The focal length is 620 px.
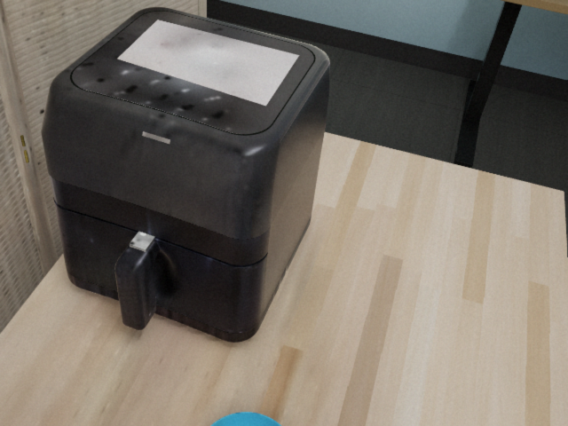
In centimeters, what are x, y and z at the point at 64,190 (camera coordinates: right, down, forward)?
(-26.9, -2.8, 76.0)

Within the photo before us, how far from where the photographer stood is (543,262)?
1018mm

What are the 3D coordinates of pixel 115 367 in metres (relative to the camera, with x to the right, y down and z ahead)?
(-0.220, 0.202, 0.811)

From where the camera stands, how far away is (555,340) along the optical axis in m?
0.905

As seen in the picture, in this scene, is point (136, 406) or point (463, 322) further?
point (463, 322)

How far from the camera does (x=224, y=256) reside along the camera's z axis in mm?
734

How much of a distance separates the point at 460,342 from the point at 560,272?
0.245 m

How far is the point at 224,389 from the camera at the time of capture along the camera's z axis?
2.632ft

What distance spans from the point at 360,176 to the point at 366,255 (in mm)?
196

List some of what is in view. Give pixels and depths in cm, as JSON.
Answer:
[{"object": "white paper", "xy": [214, 59], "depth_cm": 77.4}, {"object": "black fryer basket", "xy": [216, 296], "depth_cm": 78.6}, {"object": "black air fryer", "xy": [209, 192], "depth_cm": 67.8}]

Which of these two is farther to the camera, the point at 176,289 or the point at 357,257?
the point at 357,257

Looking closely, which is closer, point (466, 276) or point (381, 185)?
point (466, 276)

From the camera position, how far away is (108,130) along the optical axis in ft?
2.277

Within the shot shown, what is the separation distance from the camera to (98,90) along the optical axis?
704 mm

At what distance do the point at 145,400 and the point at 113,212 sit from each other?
240 mm

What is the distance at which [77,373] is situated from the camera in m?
0.800

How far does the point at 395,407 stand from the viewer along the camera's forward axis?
80.4cm

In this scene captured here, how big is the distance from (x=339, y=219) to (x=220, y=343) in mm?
317
